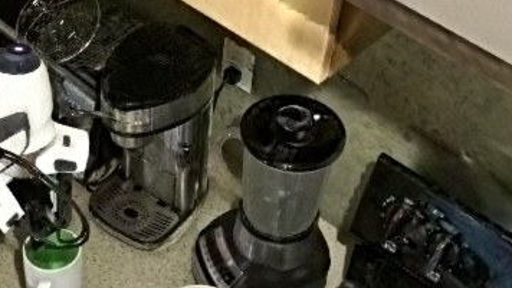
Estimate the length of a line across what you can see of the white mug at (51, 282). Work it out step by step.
Physical span: about 7.9 cm
Edges: (26, 282), (80, 282)
Span in pixels = 80 - 26 = 54 px
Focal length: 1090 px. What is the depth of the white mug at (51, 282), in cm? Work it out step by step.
Depth = focal length * physical span / span in pixels = 1090 * 7.9 / 54 = 159.5 cm
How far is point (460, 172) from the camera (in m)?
1.619
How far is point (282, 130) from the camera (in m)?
1.544
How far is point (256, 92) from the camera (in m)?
1.856
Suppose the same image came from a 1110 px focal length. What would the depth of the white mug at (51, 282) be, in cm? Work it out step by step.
Depth = focal length * physical span / span in pixels = 1110 * 7.9 / 54 = 162.4 cm
